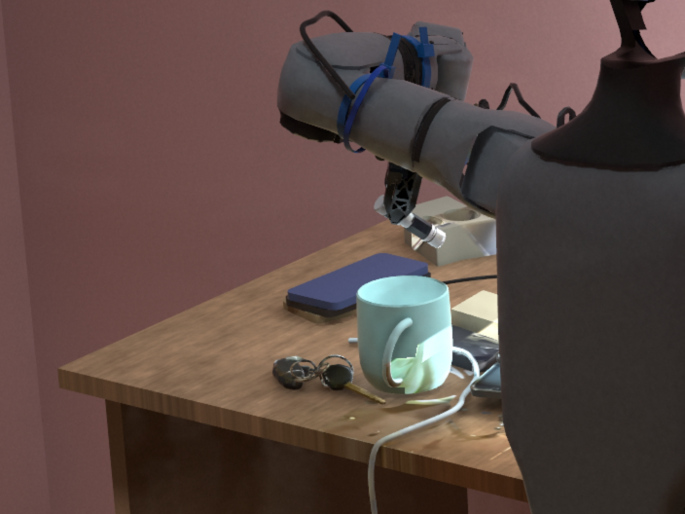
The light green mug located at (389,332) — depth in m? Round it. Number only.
2.5
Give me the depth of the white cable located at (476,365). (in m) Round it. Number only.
2.6
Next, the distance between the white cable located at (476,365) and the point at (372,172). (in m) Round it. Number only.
0.7
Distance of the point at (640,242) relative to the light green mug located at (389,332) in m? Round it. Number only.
0.6
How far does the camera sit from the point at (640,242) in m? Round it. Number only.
2.0
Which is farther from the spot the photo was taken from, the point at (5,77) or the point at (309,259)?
point at (5,77)
